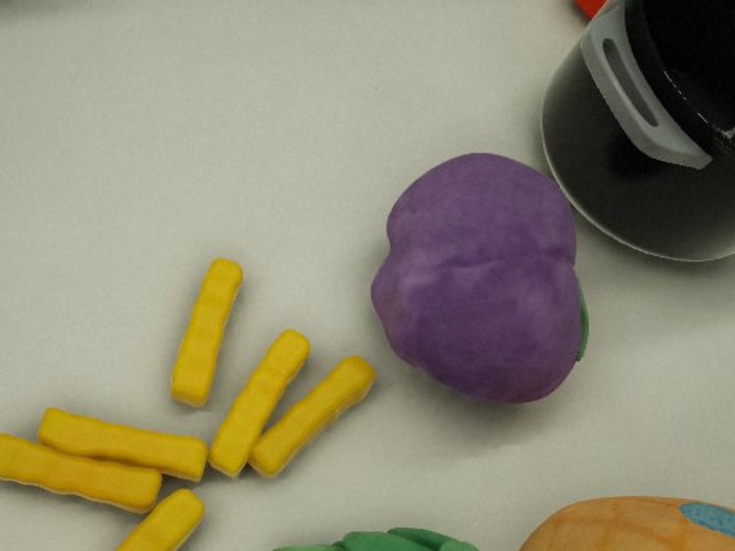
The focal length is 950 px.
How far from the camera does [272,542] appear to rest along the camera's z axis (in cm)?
30.6

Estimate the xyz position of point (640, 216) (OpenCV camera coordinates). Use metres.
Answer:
(0.101, -0.022, 0.353)

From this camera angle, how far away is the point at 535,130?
1.310 ft

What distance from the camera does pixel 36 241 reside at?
12.85 inches

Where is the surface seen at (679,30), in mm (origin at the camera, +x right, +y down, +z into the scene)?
(133, -104, 407)

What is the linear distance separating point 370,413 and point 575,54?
0.16 meters

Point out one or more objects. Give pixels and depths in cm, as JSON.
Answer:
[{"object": "yellow fry", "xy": [254, 404], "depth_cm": 31.0}, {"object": "purple plush vegetable", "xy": [468, 222], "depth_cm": 30.3}]

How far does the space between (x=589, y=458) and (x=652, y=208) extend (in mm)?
93

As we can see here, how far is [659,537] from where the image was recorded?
0.861ft

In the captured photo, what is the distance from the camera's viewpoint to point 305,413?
31.2cm

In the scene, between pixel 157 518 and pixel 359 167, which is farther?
pixel 359 167

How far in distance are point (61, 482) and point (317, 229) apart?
0.13 m

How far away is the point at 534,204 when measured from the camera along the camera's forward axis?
1.007 feet

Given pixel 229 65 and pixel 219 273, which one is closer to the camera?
pixel 219 273

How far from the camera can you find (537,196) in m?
0.31

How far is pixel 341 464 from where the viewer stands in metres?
0.32

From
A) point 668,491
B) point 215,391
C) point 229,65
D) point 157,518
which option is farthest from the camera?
point 229,65

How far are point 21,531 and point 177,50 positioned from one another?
0.19 metres
